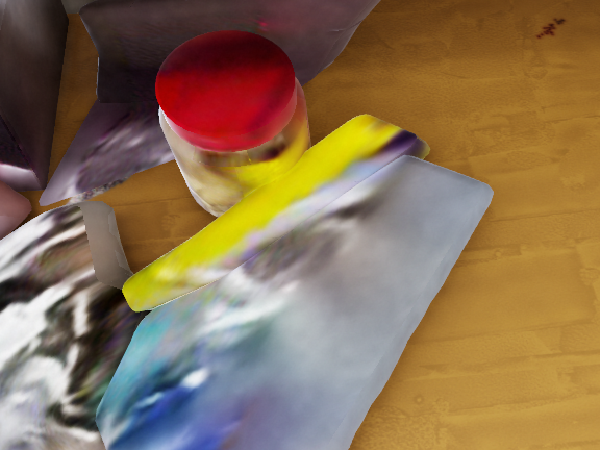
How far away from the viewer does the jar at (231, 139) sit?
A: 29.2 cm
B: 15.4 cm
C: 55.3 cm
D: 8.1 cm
C
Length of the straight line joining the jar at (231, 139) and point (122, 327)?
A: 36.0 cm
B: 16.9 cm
B
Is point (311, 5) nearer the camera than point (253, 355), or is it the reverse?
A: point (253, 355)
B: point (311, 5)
A
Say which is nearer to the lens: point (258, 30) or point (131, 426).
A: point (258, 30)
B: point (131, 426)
B
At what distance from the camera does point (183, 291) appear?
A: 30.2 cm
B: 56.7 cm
B
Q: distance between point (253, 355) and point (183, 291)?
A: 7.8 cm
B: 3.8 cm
A
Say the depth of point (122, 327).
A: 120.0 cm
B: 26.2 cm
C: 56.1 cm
C
